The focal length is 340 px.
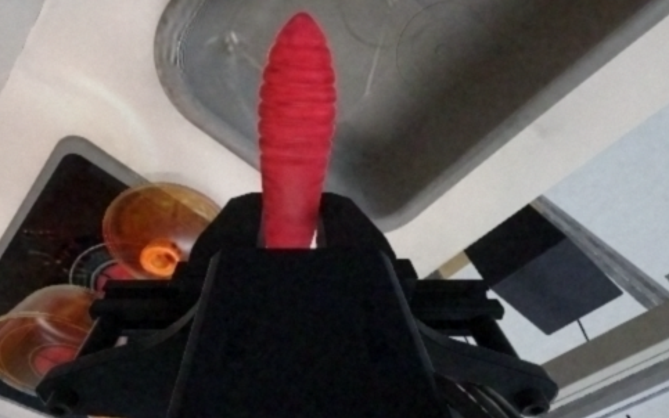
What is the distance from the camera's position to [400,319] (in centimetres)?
4.5

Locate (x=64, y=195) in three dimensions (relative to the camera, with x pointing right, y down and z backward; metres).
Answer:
(-0.167, -0.009, -0.181)

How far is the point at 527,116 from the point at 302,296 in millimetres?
189

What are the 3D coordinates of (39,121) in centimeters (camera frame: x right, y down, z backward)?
(-16.7, -4.9, -15.8)

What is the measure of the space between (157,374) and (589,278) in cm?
82.0

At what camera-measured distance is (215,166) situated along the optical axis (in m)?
0.19

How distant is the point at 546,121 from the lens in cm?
20.2

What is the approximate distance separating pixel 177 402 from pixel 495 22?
262mm

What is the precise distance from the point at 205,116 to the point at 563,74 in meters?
0.18

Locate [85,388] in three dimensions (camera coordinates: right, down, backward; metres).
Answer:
(-0.050, 0.034, -0.064)

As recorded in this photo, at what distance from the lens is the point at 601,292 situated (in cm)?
74.7

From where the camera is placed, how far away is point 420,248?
0.24m

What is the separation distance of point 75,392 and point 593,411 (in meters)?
0.37

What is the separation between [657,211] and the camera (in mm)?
1132

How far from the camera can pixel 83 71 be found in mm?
148

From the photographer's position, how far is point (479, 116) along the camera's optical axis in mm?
205

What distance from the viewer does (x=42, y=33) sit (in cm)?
13.6
